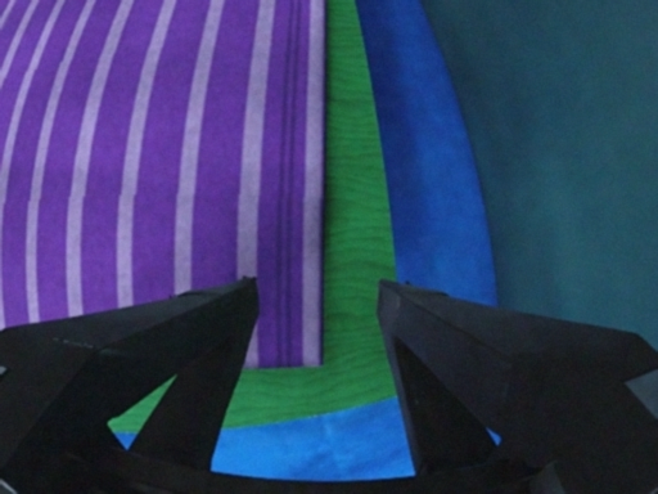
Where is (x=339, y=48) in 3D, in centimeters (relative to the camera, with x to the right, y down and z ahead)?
(0.6, -10.1, 13.8)

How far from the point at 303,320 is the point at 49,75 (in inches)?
6.95

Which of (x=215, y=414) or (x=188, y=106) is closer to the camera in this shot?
(x=215, y=414)

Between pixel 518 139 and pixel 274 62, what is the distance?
195 mm

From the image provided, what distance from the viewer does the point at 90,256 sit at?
0.10 metres

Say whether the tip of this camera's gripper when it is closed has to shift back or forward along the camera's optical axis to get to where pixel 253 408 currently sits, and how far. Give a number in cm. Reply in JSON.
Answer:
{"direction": "forward", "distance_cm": 1.9}

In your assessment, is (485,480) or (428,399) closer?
(485,480)

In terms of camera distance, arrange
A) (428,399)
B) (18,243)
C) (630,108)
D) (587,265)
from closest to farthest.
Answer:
(428,399)
(18,243)
(630,108)
(587,265)

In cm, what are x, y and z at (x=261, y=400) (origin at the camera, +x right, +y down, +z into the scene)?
(-2.9, 6.7, 12.4)

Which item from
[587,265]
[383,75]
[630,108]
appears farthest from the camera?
[383,75]

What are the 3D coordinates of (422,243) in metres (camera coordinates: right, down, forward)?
(0.073, -0.003, 0.239)

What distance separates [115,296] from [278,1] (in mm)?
159

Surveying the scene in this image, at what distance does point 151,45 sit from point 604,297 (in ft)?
1.03

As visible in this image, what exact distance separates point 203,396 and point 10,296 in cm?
12.0

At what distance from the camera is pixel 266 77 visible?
12.4 centimetres

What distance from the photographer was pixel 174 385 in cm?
7.0

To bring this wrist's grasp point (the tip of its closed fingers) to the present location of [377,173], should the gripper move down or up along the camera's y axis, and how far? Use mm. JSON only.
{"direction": "up", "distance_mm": 47}

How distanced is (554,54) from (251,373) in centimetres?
27.8

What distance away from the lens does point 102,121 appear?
0.10 m

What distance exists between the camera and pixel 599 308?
0.17m

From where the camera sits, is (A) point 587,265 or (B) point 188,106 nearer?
(B) point 188,106

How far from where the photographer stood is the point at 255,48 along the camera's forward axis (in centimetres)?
12.3

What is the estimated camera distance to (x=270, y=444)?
0.672ft

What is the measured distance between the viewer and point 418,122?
0.24 m

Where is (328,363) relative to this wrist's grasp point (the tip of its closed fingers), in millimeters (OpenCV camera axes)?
(4, 38, 28)

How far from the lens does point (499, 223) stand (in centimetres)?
24.2

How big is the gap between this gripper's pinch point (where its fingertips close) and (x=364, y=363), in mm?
55
